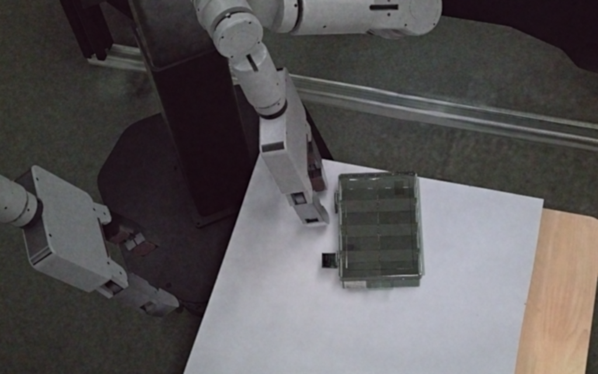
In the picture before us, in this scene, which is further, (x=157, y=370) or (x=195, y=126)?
(x=157, y=370)

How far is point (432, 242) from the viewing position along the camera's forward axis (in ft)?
5.400

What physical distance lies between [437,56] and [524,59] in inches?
9.26

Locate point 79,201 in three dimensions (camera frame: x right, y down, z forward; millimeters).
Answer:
(-314, 20, 1422)

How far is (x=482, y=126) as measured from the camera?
2549 millimetres

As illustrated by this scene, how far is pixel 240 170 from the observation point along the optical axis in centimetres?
211.6

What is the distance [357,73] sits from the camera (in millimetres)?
2723

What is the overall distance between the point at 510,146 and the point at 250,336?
1.195 meters

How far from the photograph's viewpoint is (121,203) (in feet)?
7.403

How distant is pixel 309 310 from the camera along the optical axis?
160.0 centimetres

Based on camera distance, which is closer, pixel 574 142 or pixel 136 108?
pixel 574 142

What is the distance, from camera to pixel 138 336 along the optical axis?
2.367m

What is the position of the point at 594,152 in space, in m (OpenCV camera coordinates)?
(0.745, -0.086, 2.508)

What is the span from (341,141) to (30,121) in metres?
0.867

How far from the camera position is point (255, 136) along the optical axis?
7.623 feet

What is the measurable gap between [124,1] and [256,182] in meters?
1.018

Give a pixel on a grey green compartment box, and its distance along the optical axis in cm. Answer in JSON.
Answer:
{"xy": [363, 244], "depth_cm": 160.2}

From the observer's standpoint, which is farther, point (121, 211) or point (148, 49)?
point (121, 211)
